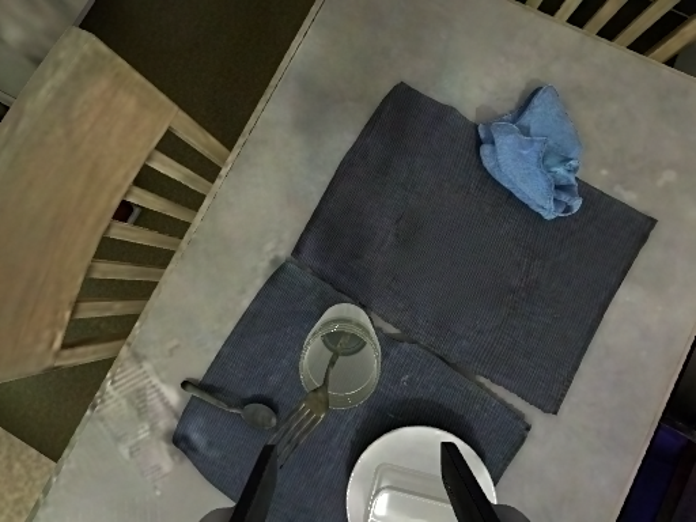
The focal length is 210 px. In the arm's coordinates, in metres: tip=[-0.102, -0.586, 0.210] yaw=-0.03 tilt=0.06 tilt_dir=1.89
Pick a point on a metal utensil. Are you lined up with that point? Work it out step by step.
Metal utensil: pixel (258, 418)
Spot straight below the gripper: (354, 340)
Gap right in the image ≈ -0.140 m
Gap up in the image ≈ -0.110 m
Image right, in the arm's axes = (cos(yaw), sin(yaw)) = (cos(-0.03), sin(-0.03)) = (1.000, -0.030)
Image up, in the arm's axes = (-sin(yaw), cos(yaw)) = (0.030, 1.000)
Move = gap right × image right + gap up × image up = -0.140 × (1.000, -0.030) + (-0.110) × (0.030, 1.000) = (-0.143, -0.106) m
Target = tip + move = (-0.102, -0.586) + (-0.143, -0.106) = (-0.245, -0.692) m
Distance to move = √((-0.143)² + (-0.106)²) = 0.178 m
Lined up (within 0.02 m)? 0.178 ≥ 0.02, so no
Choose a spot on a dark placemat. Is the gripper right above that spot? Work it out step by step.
Dark placemat: pixel (453, 242)
Spot straight below the gripper: (354, 340)
Gap right in the image ≈ 0.151 m
Gap up in the image ≈ 0.145 m
Image right, in the arm's axes = (cos(yaw), sin(yaw)) = (cos(-0.03), sin(-0.03)) = (1.000, -0.030)
Image up, in the arm's axes = (-sin(yaw), cos(yaw)) = (0.030, 1.000)
Move = gap right × image right + gap up × image up = 0.151 × (1.000, -0.030) + 0.145 × (0.030, 1.000) = (0.155, 0.140) m
Target = tip + move = (-0.102, -0.586) + (0.155, 0.140) = (0.053, -0.446) m
Distance to move = √(0.155² + 0.140²) = 0.209 m
Lined up (within 0.02 m)? 0.209 ≥ 0.02, so no
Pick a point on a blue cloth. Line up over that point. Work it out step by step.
Blue cloth: pixel (530, 147)
Spot straight below the gripper: (354, 340)
Gap right in the image ≈ 0.236 m
Gap up in the image ≈ 0.266 m
Image right, in the arm's axes = (cos(yaw), sin(yaw)) = (cos(-0.03), sin(-0.03)) = (1.000, -0.030)
Image up, in the arm's axes = (-sin(yaw), cos(yaw)) = (0.030, 1.000)
Move = gap right × image right + gap up × image up = 0.236 × (1.000, -0.030) + 0.266 × (0.030, 1.000) = (0.244, 0.259) m
Target = tip + move = (-0.102, -0.586) + (0.244, 0.259) = (0.142, -0.327) m
Distance to move = √(0.244² + 0.259²) = 0.356 m
Lined up to begin with (within 0.02 m)? 0.356 ≥ 0.02, so no
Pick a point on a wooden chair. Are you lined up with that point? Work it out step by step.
Wooden chair: pixel (61, 162)
Spot straight below the gripper: (354, 340)
Gap right in the image ≈ -0.341 m
Gap up in the image ≈ 0.229 m
Image right, in the arm's axes = (cos(yaw), sin(yaw)) = (cos(-0.03), sin(-0.03)) = (1.000, -0.030)
Image up, in the arm's axes = (-sin(yaw), cos(yaw)) = (0.030, 1.000)
Move = gap right × image right + gap up × image up = -0.341 × (1.000, -0.030) + 0.229 × (0.030, 1.000) = (-0.334, 0.239) m
Target = tip + move = (-0.102, -0.586) + (-0.334, 0.239) = (-0.436, -0.347) m
Distance to move = √((-0.334)² + 0.239²) = 0.411 m
Lined up (within 0.02 m)? 0.411 ≥ 0.02, so no
